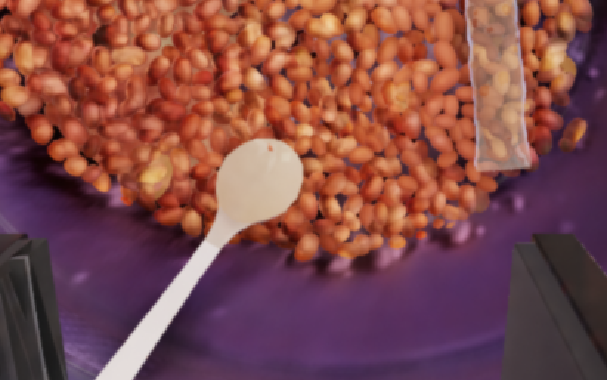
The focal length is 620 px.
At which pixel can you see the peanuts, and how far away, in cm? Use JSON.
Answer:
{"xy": [86, 39], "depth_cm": 24.7}

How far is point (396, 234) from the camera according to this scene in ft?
0.895

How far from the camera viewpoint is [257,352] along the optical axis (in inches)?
8.33

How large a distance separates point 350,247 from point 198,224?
0.064 m

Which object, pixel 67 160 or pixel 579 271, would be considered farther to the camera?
pixel 67 160

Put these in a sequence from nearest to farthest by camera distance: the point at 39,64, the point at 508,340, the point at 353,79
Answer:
the point at 508,340 → the point at 39,64 → the point at 353,79

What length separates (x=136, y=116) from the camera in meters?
0.251

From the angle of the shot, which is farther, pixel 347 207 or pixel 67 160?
pixel 347 207

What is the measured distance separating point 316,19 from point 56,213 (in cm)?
12.8

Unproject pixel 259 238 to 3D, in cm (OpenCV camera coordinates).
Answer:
(-1.9, 2.1, 26.9)

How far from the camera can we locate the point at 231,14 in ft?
0.913

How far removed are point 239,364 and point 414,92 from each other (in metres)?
0.130

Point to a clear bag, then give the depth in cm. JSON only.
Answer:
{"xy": [499, 73], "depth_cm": 24.2}

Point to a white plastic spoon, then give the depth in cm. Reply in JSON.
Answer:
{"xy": [269, 185], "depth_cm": 25.6}

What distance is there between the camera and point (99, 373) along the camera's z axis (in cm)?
18.8

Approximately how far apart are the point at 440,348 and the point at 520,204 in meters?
0.083

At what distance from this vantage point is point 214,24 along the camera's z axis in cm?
26.6

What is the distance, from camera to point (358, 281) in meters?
0.250

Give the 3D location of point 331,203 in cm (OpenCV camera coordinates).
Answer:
(1.2, 0.6, 26.7)

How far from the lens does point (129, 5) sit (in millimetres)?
254
